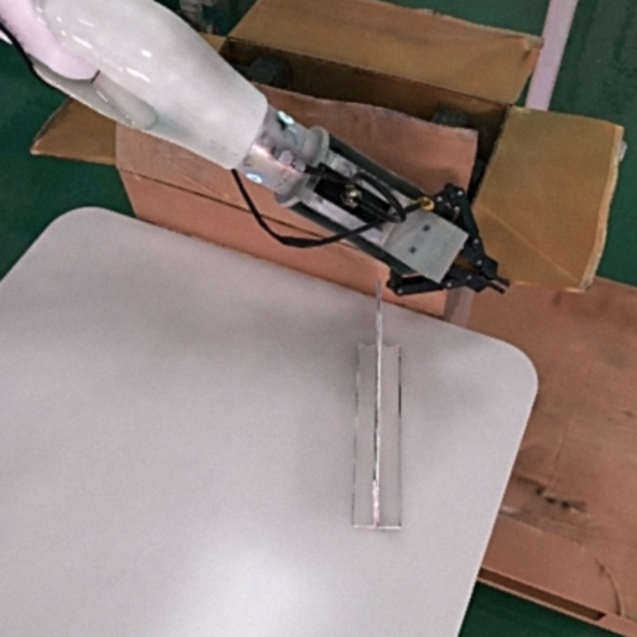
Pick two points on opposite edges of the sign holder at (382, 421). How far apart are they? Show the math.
True size ≈ 19.3 cm
Edge pixels: (376, 311), (376, 526)
Size in the image = 526 - 311 = 215 px
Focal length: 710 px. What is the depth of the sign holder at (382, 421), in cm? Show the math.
Depth = focal length × true size / size in the image = 710 × 19.3 / 215 = 63.7 cm
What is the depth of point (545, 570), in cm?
112.7
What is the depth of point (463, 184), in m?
0.665
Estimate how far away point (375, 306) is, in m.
0.780
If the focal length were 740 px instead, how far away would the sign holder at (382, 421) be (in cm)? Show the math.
Depth = focal length × true size / size in the image = 740 × 19.3 / 215 = 66.4 cm
